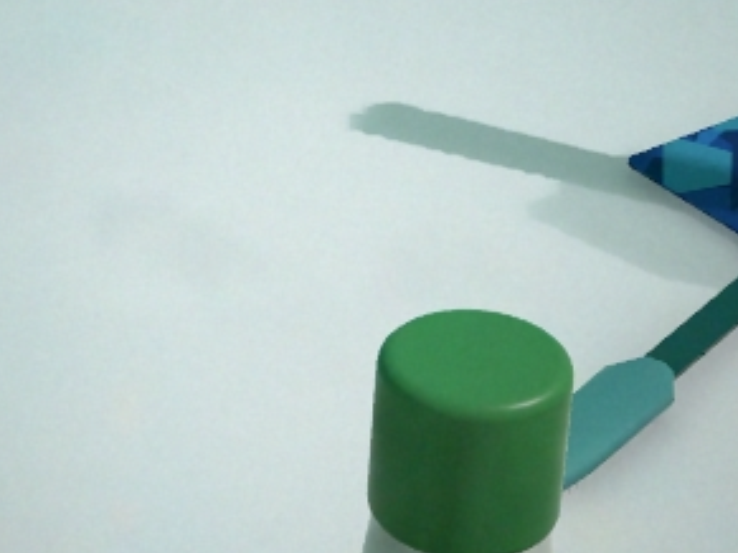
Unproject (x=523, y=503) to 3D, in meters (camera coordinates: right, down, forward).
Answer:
(0.018, 0.026, 0.485)

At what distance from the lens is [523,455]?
0.481 meters

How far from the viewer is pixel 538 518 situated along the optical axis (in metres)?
0.488

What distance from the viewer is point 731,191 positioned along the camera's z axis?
2.715ft

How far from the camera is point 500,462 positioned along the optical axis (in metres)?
0.480

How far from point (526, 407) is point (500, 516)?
0.047ft

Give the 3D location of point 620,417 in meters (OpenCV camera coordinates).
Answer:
(0.045, 0.025, 0.748)

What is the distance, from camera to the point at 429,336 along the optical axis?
48.8cm

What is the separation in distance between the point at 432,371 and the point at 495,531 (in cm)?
2.0

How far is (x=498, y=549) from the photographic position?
0.486 m

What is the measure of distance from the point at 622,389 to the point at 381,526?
0.881 ft

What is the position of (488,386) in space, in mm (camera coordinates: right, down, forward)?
(14, 13, 480)

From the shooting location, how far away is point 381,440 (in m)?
0.486

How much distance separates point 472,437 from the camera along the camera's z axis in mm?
478

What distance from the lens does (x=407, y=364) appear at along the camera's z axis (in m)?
0.483
